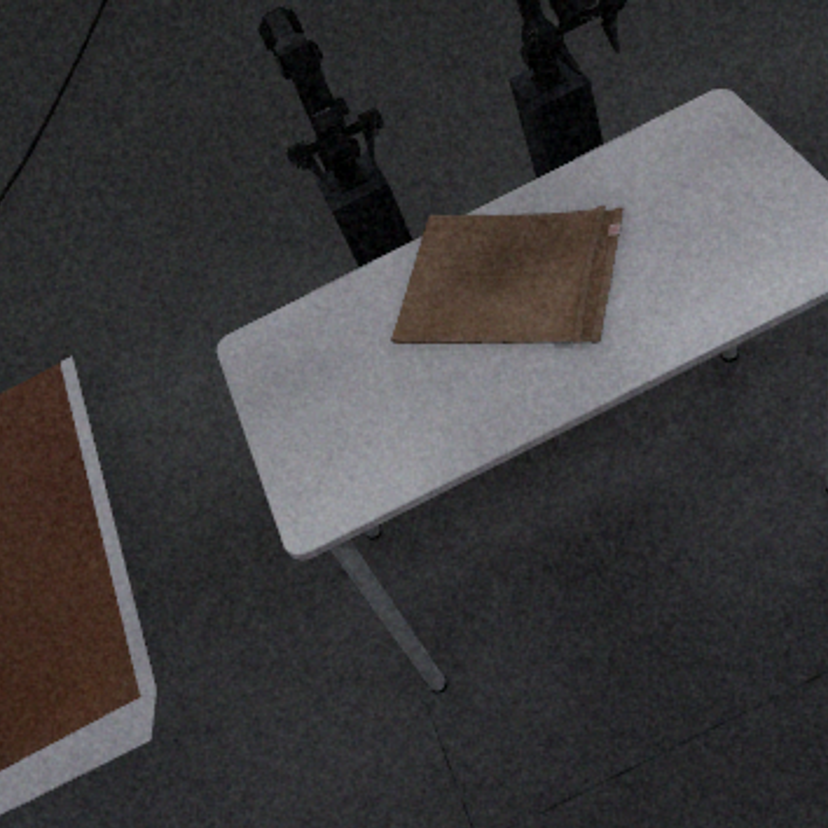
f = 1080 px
The distance between the lens and the brown folded sheet is 2.08 meters.
The real width of the brown folded sheet is roughly 0.41 meters.
